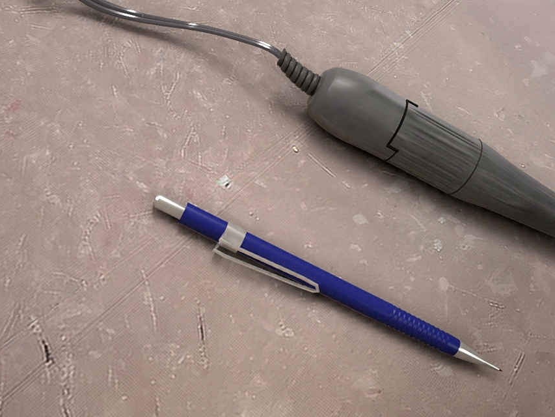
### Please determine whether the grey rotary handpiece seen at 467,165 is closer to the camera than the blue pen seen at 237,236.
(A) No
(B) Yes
(A) No

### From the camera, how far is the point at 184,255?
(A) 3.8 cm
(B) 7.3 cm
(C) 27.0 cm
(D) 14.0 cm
(C) 27.0 cm

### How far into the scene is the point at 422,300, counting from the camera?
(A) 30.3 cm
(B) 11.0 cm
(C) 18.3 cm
(A) 30.3 cm

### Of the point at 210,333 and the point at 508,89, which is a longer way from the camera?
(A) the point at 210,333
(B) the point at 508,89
(B) the point at 508,89

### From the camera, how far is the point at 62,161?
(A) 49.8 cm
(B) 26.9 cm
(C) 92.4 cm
(B) 26.9 cm

